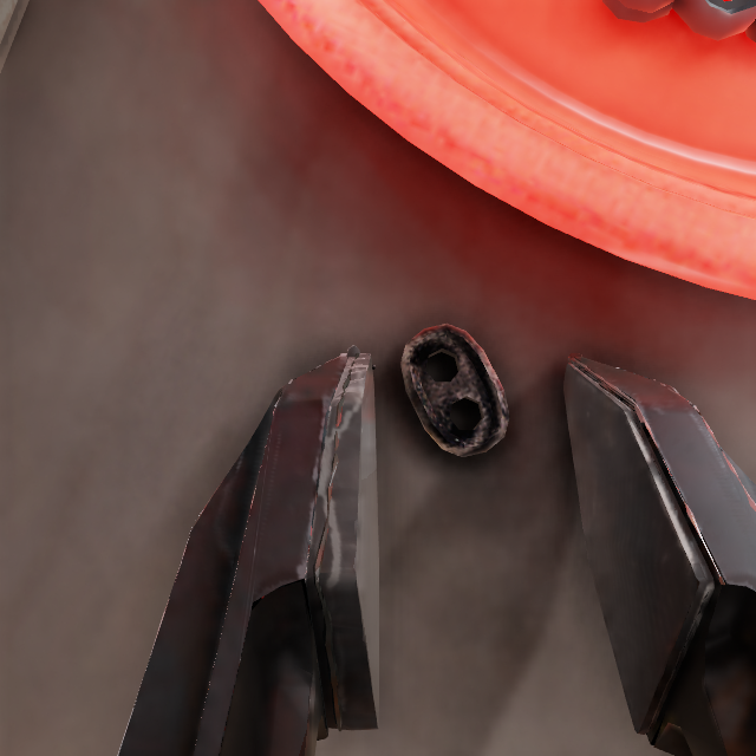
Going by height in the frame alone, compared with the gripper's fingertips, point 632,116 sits higher.
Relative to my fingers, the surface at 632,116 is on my right.
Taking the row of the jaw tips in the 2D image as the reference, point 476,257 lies above it.
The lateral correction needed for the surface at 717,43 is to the right.
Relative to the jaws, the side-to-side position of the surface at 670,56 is 0.03 m right.
